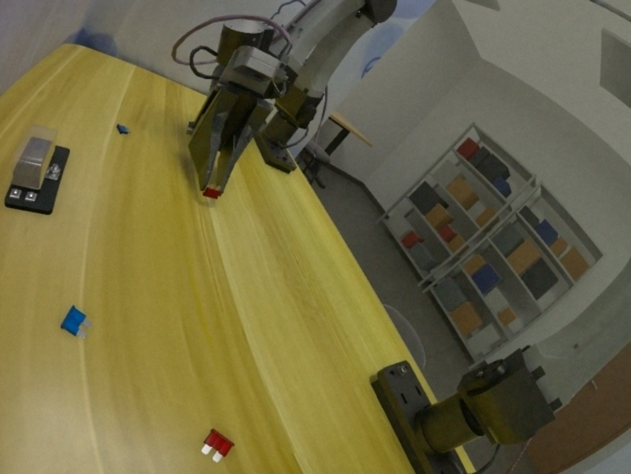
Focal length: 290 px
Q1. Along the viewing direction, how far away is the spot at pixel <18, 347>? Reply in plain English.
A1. It's 9.9 cm away.

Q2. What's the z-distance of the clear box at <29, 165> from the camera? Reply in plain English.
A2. About 14.5 cm from the camera.

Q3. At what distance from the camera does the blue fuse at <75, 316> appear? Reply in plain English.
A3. Depth: 14.3 cm.

